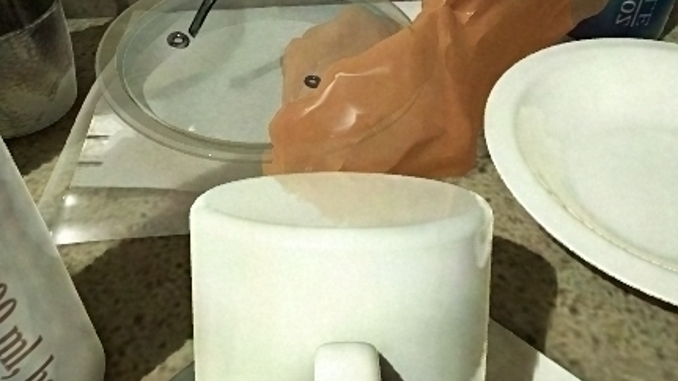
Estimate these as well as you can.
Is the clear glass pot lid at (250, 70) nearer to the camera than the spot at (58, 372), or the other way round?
The spot at (58, 372).
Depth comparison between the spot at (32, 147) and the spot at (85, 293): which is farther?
The spot at (32, 147).
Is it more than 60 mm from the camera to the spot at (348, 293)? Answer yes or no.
Yes.
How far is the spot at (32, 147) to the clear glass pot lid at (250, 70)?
Approximately 157 mm.
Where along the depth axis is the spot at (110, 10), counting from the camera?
Approximately 481 mm.
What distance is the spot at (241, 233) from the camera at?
Approximately 144 mm.
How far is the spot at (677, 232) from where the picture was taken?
Approximately 313 mm.
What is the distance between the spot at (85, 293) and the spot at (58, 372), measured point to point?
Approximately 76 mm.
